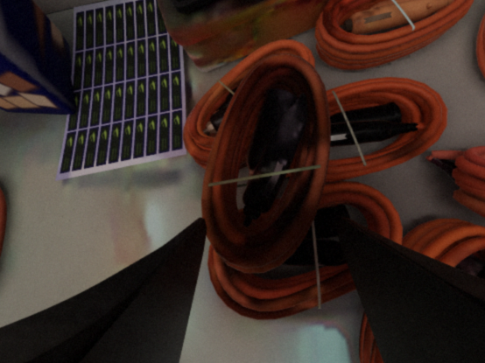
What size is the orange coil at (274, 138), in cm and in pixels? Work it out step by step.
Real size ≈ 14.0 cm
Edge pixels: (241, 271), (295, 55)
Apparent size = √((295 - 241)² + (271 - 55)²) = 223 px
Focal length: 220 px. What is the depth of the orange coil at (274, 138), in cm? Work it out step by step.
Depth = focal length · real size / apparent size = 220 · 14.0 / 223 = 13.8 cm
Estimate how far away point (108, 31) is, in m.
0.270
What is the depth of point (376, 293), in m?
0.085
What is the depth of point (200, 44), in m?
0.212
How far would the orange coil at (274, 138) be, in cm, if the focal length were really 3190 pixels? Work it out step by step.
Depth = focal length · real size / apparent size = 3190 · 14.0 / 223 = 200.3 cm
